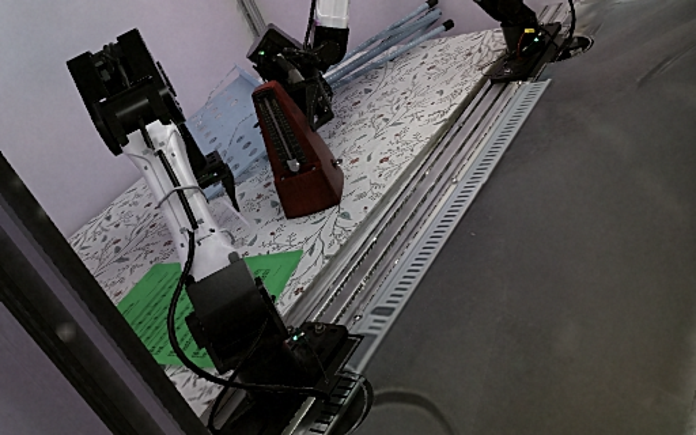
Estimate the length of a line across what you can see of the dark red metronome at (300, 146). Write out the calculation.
True size ≈ 18.4 cm
Edges: (287, 94), (318, 211)
Size in the image = √((318 − 287)² + (211 − 94)²) = 121 px
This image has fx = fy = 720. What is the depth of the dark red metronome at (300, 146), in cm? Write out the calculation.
Depth = focal length × true size ÷ size in the image = 720 × 18.4 ÷ 121 = 109.5 cm
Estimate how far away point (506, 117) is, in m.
1.112
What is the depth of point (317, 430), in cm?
74.1
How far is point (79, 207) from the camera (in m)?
1.490
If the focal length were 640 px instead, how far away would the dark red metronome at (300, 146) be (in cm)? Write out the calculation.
Depth = focal length × true size ÷ size in the image = 640 × 18.4 ÷ 121 = 97.3 cm
